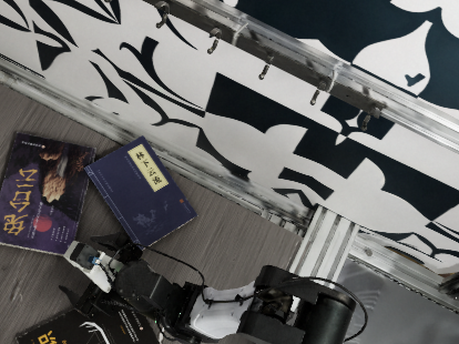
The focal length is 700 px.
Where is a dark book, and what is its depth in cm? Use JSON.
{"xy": [40, 225], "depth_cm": 122.7}
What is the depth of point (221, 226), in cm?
129.3
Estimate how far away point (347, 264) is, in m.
1.31
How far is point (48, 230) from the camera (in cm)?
122.7
